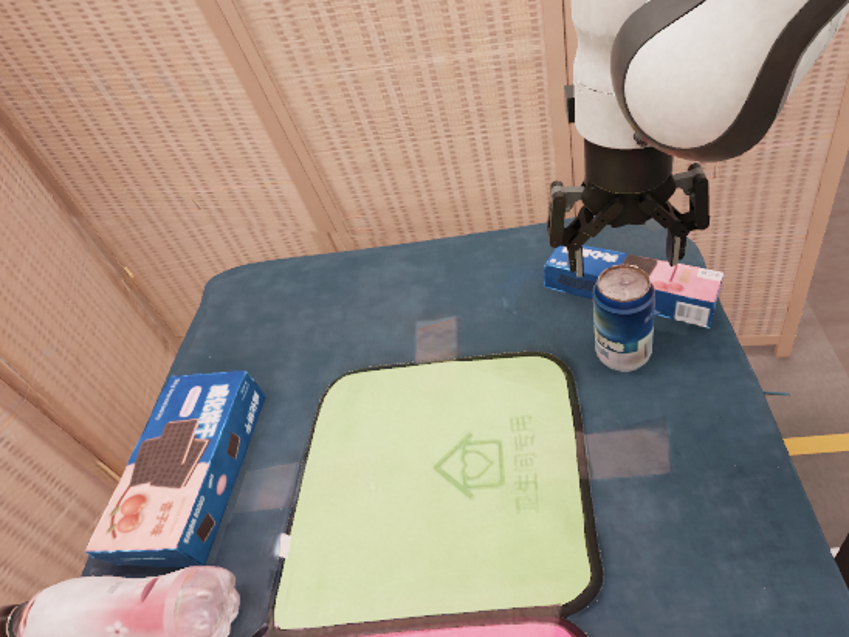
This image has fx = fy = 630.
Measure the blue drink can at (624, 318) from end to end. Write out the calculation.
Physical size ≈ 12.0 cm
Edges: (624, 265), (624, 371)
Size in the image = 371 - 265 = 106 px
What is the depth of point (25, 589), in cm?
100.0
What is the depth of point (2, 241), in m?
1.11
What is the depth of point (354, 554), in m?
0.59
